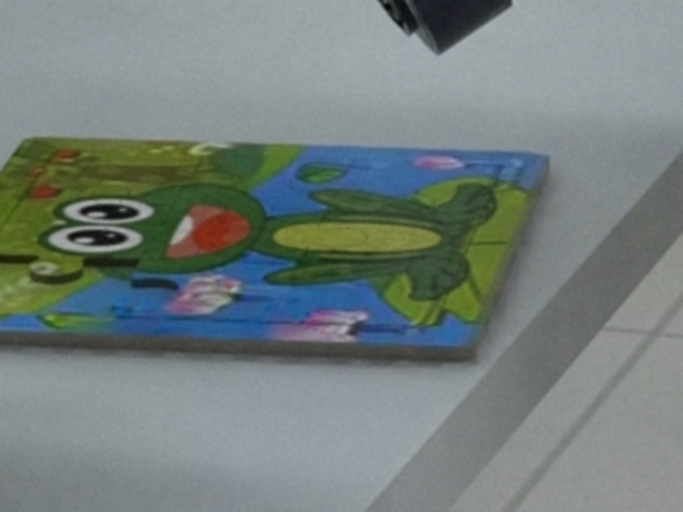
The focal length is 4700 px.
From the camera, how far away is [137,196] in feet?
4.17

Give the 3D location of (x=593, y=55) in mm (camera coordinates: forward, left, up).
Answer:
(1392, -74, 59)

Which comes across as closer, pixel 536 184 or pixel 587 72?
pixel 536 184

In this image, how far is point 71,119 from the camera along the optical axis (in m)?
1.35

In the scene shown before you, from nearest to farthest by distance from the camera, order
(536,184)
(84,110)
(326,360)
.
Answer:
(326,360) < (536,184) < (84,110)

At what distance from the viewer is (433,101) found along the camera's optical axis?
135.5 centimetres

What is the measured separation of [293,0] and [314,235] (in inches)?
8.98

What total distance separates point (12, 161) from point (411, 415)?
0.694ft

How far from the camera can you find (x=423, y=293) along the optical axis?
1194 mm

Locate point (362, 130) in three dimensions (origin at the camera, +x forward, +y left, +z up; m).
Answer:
(1.333, -0.006, 0.035)

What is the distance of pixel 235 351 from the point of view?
3.837 ft

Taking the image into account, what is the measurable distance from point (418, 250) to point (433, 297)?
35 millimetres

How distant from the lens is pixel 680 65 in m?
1.38

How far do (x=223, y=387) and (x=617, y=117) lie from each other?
8.95 inches

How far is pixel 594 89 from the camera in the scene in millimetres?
1362

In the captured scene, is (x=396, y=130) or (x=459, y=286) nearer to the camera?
(x=459, y=286)

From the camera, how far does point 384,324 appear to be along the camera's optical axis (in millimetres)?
1174
